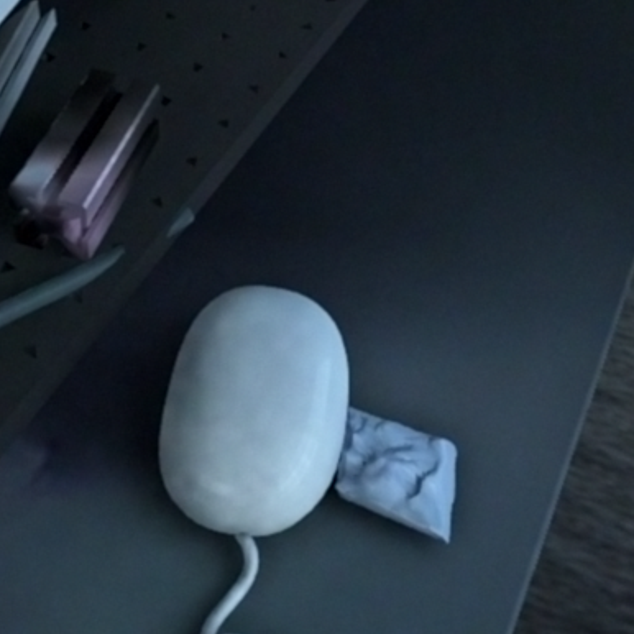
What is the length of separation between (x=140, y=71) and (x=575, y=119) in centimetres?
18.3

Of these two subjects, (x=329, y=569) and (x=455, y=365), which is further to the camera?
(x=455, y=365)

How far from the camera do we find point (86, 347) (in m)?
0.364

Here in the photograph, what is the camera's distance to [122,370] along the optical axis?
0.362 meters

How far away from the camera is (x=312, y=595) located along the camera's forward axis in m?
0.317

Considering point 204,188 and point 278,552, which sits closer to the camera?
point 278,552

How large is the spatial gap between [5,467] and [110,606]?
5.5cm

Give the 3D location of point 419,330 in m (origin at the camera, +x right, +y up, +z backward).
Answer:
(0.035, -0.005, -0.386)

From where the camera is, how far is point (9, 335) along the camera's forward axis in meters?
0.351

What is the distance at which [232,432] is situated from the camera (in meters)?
0.316

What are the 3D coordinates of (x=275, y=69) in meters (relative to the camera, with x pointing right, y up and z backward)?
(-0.017, 0.100, -0.454)

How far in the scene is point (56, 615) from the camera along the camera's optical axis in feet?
1.005

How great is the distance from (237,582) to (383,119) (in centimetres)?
21.8

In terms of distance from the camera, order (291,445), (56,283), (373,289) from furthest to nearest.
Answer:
1. (373,289)
2. (56,283)
3. (291,445)

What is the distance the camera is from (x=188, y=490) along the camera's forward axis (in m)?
0.316

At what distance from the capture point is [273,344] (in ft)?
1.100

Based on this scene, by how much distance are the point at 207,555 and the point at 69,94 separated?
196 millimetres
